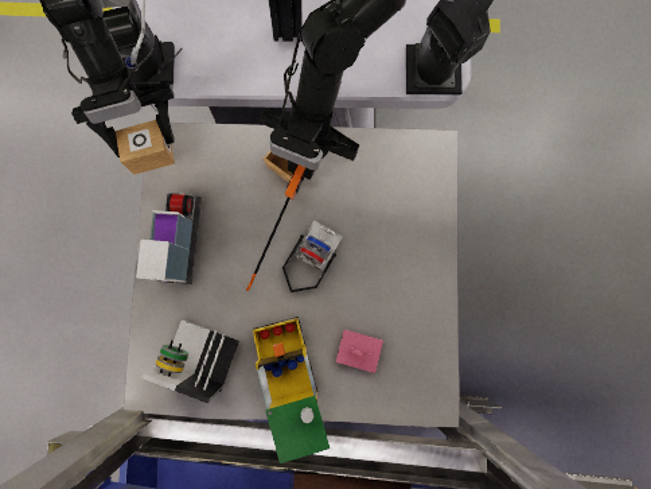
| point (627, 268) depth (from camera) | 1622 millimetres |
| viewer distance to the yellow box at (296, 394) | 701 millimetres |
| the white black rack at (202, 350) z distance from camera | 734 millimetres |
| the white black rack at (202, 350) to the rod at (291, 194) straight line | 322 millimetres |
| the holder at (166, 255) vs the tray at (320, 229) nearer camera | The holder |
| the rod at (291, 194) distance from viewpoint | 696 millimetres |
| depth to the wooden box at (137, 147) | 676 millimetres |
